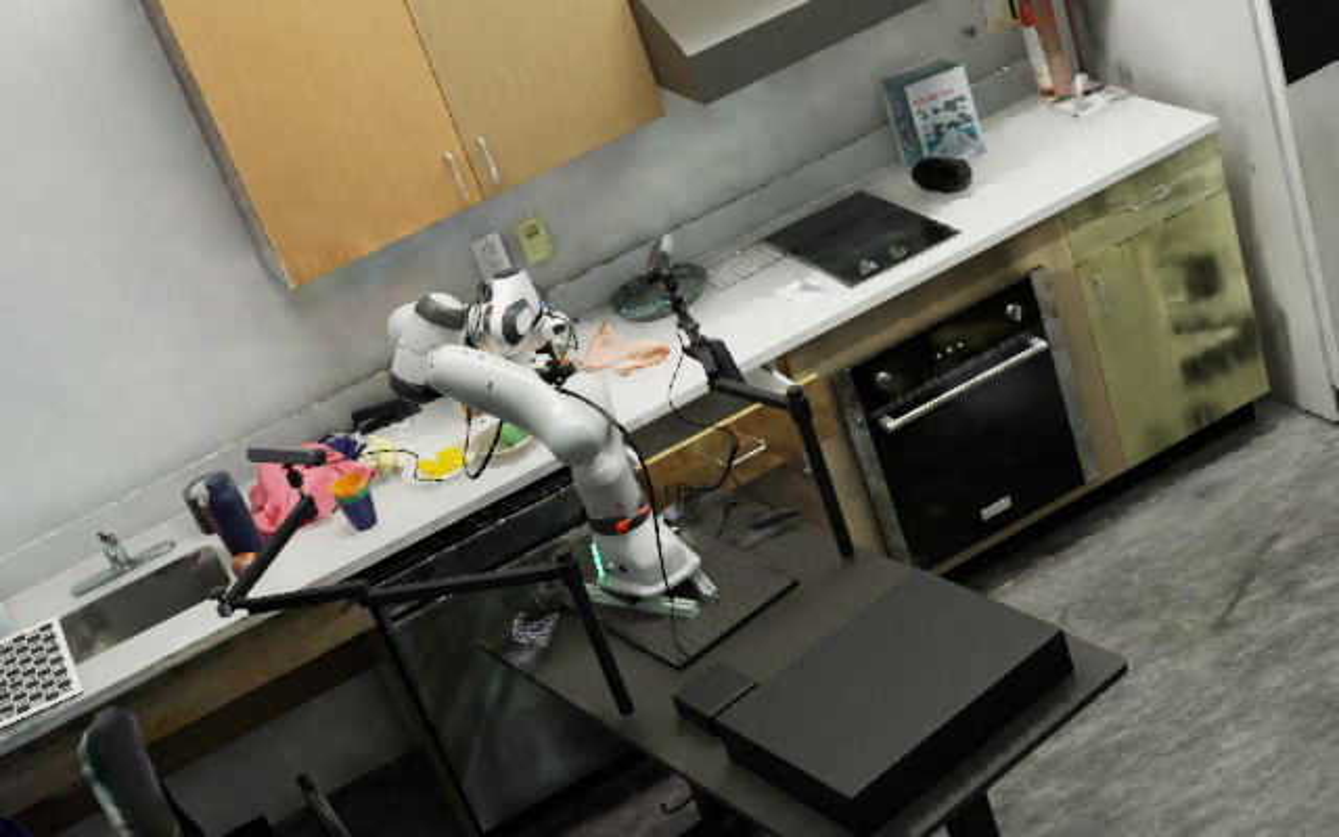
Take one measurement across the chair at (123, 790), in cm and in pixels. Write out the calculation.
Actual size ≈ 12.1 cm
Edge pixels: (100, 805), (156, 771)
Apparent size = sqrt((156 - 100)^2 + (805 - 771)^2) = 66 px
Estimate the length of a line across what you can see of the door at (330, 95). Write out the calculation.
Actual size ≈ 46.1 cm
Edge pixels: (224, 145), (424, 53)
Apparent size = sqrt((424 - 224)^2 + (145 - 53)^2) = 220 px
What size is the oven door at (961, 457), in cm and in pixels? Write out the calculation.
Actual size ≈ 59.3 cm
Edge pixels: (870, 505), (1079, 396)
Apparent size = sqrt((1079 - 870)^2 + (505 - 396)^2) = 236 px
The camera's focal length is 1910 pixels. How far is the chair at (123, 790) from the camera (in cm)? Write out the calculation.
Distance = focal length * actual size / apparent size = 1910 * 12.1 / 66 = 350.2 cm
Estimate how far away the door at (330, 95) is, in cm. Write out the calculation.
Distance = focal length * actual size / apparent size = 1910 * 46.1 / 220 = 400.2 cm
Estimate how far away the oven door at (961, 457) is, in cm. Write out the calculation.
Distance = focal length * actual size / apparent size = 1910 * 59.3 / 236 = 479.9 cm
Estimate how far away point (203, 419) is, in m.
4.444
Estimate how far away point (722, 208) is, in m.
4.795
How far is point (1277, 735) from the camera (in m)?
3.935
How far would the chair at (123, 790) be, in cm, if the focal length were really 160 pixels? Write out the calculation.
Distance = focal length * actual size / apparent size = 160 * 12.1 / 66 = 29.3 cm
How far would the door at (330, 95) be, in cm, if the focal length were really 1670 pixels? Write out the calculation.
Distance = focal length * actual size / apparent size = 1670 * 46.1 / 220 = 349.9 cm
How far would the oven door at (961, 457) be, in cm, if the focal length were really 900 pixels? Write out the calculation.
Distance = focal length * actual size / apparent size = 900 * 59.3 / 236 = 226.1 cm
